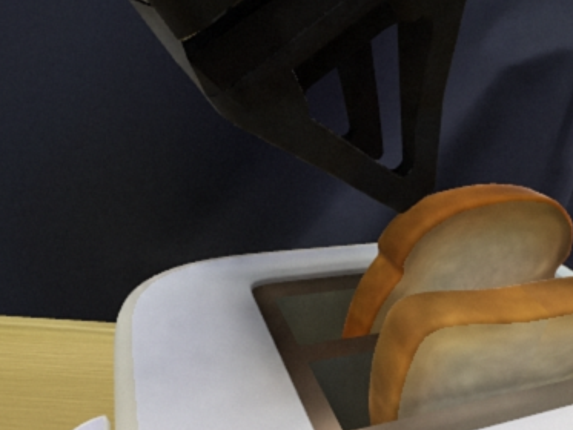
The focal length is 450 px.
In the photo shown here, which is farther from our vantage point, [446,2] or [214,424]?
[214,424]

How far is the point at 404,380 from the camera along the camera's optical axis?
137 mm

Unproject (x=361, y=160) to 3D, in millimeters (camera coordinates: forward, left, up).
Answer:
(124, -21, 15)

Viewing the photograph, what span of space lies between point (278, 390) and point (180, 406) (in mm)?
29

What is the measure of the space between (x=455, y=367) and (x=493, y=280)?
0.203 feet

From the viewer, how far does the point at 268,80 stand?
9.0cm

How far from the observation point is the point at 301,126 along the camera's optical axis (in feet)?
0.337

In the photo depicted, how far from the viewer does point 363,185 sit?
13.0 centimetres

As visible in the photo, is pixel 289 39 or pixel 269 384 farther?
pixel 269 384

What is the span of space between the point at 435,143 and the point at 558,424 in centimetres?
9.2

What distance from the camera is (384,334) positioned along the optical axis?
143 mm

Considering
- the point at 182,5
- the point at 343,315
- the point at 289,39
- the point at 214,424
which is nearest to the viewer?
the point at 182,5

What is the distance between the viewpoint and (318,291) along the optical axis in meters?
0.192

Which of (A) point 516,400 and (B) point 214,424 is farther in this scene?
(A) point 516,400

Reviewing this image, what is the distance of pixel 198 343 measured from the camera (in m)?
0.154

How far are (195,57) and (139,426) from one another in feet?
0.324

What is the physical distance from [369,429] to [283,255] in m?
0.088

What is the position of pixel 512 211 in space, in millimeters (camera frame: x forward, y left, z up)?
(174, -85, 2)

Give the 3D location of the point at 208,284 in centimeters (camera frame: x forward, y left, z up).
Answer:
(18.2, 3.1, -2.8)

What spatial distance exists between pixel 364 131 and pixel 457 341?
76 millimetres

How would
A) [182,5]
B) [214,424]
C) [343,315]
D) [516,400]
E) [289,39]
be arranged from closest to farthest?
1. [182,5]
2. [289,39]
3. [214,424]
4. [516,400]
5. [343,315]

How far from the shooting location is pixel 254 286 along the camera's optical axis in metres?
0.188

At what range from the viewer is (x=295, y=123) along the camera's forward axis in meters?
0.101
